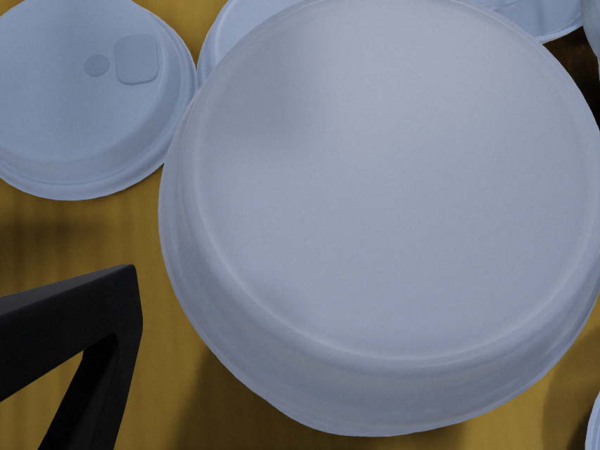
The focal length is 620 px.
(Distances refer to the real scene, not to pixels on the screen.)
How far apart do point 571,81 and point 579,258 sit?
1.25 inches

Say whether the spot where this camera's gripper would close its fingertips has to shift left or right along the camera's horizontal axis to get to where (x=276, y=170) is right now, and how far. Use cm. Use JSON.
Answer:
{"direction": "left", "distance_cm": 1.8}

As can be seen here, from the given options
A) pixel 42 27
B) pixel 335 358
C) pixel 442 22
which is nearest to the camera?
pixel 335 358

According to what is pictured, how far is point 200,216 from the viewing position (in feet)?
0.321

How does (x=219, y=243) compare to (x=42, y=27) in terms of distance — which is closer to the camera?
(x=219, y=243)

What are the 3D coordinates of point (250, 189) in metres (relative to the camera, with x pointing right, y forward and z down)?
(-0.008, 0.100, -0.006)

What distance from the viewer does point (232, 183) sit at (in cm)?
10.1

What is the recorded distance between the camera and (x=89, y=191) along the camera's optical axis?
0.217 meters

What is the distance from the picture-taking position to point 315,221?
9.8 centimetres

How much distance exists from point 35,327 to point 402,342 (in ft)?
0.165

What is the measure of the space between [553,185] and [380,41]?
0.126 feet

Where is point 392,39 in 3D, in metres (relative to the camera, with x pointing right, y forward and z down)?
(0.016, 0.109, -0.033)

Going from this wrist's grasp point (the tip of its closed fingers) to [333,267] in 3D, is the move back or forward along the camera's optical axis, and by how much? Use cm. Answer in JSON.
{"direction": "back", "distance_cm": 2.3}

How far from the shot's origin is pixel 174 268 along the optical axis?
10.8cm

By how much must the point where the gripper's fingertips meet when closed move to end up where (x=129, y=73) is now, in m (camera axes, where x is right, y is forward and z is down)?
(-0.073, 0.097, -0.066)

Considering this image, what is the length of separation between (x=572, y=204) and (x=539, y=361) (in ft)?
0.085

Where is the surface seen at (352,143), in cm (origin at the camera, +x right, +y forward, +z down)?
(0.9, 10.3, -1.4)

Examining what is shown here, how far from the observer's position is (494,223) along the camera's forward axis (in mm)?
98

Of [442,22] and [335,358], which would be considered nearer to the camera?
[335,358]

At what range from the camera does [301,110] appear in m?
0.105

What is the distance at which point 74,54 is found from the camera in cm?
22.0

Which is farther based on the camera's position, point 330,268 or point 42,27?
point 42,27

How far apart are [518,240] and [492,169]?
0.012 metres

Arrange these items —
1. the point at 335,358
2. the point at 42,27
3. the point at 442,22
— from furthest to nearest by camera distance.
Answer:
the point at 42,27
the point at 442,22
the point at 335,358

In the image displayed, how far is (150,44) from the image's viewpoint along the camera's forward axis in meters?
0.219

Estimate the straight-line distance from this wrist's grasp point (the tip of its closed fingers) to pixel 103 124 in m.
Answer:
0.131
